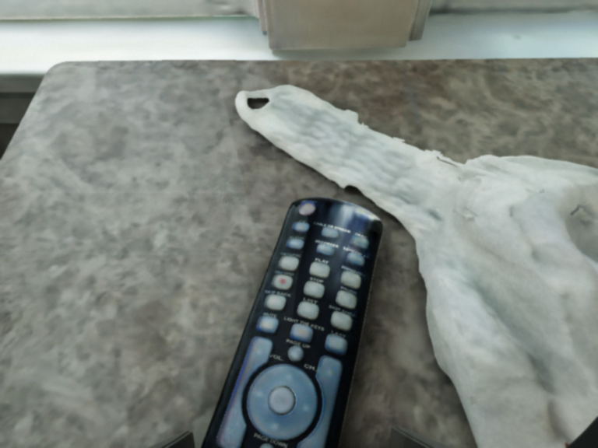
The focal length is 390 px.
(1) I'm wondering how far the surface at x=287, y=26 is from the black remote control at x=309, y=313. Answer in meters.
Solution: 0.28
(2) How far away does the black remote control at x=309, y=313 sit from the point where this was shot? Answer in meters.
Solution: 0.16
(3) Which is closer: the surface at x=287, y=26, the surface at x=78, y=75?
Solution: surface at x=78, y=75
